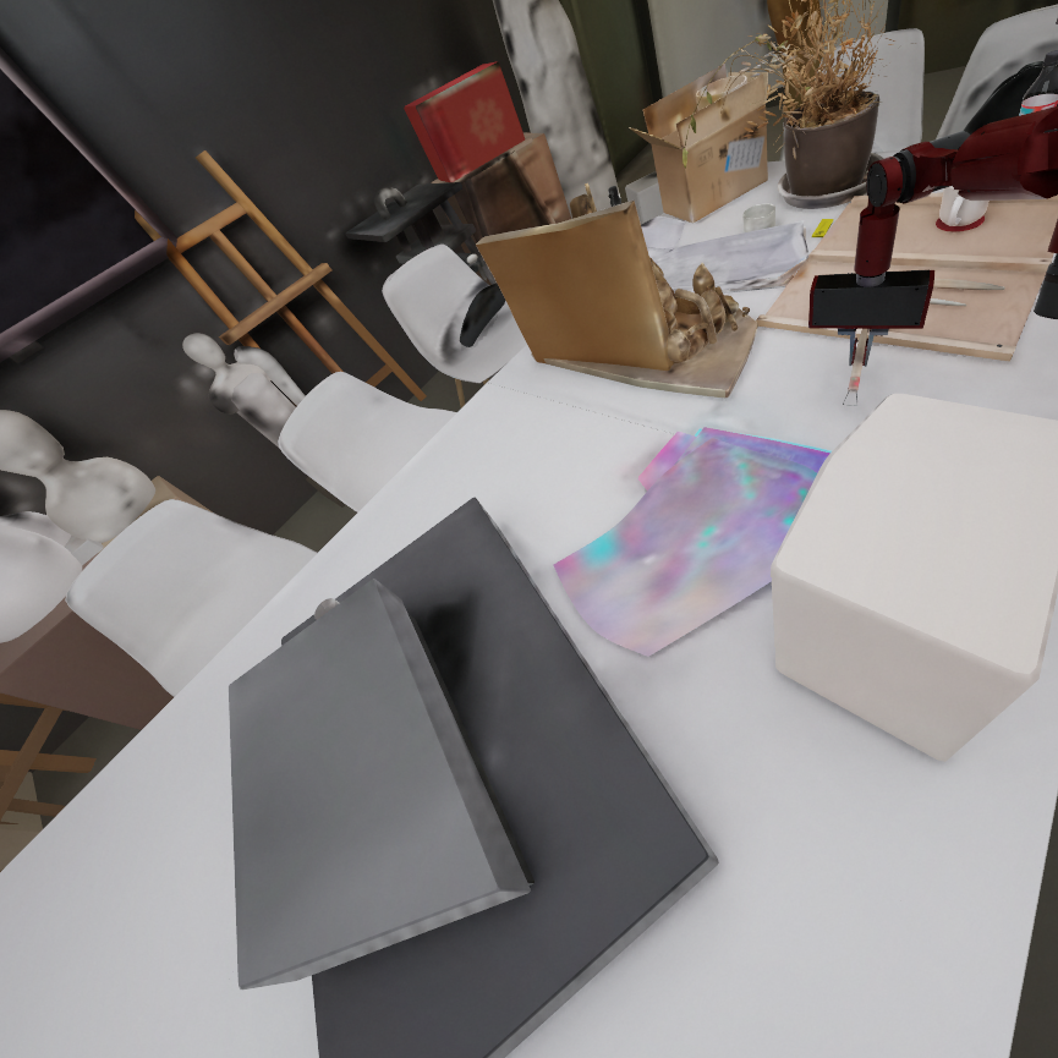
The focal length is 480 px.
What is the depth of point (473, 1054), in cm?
42.8
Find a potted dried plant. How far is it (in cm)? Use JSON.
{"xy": [827, 151], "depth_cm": 122.9}
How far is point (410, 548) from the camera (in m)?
0.856
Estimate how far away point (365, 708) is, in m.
0.554
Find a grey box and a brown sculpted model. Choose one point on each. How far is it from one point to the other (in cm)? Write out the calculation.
Grey box: at (412, 844), depth ~ 44.8 cm
Brown sculpted model: at (601, 312), depth ~ 101.7 cm
Offset in the image plane ~ 70.5 cm
Depth offset = 101.7 - 44.8 = 56.9 cm
Distance = sqrt(offset in the image plane**2 + depth offset**2) = sqrt(70.5**2 + 56.9**2) = 90.6 cm
